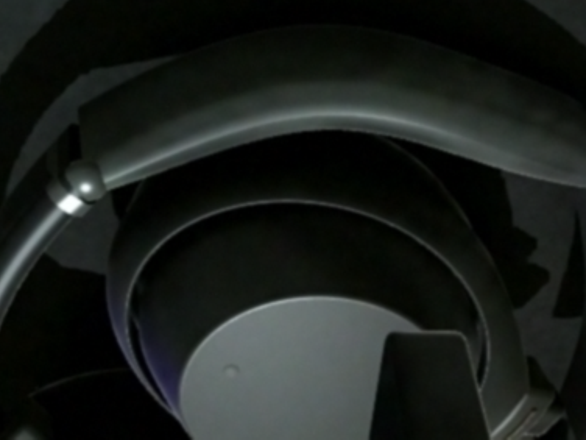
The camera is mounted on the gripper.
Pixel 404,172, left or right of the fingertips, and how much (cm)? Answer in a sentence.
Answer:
The lateral shift required before the jaws line up with pixel 404,172 is 4.6 centimetres to the right.
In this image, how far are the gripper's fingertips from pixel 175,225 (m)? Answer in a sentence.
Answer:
From the end effector fingertips to pixel 175,225 it is 0.104 metres.
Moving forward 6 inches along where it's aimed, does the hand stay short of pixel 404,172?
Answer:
no
